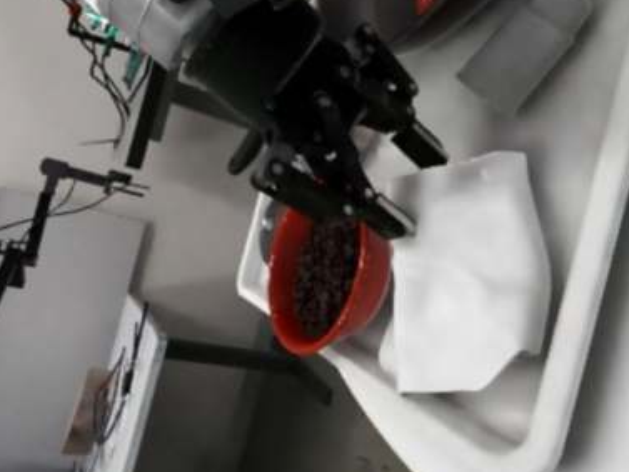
Depth estimate for the red bowl located at [286, 254], please. Reply in plain English. -> That's 46.4 cm.
Depth comparison between the grey cylindrical shaker located at [504, 85] and point [297, 394]: which is farther? Reply in plain English. -> That's point [297, 394].
please estimate depth for the towel located at [479, 254]
Reply in plain English. -> That's 26.5 cm.
Which of these two is further from the camera: point [599, 261], point [139, 180]? Reply in plain English. -> I'd go with point [139, 180].
depth check: point [439, 209] vs point [167, 384], which is farther
Reply in plain English. -> Point [167, 384] is farther.
I wonder if point [564, 392] is further away from the camera than point [299, 261]. -> no
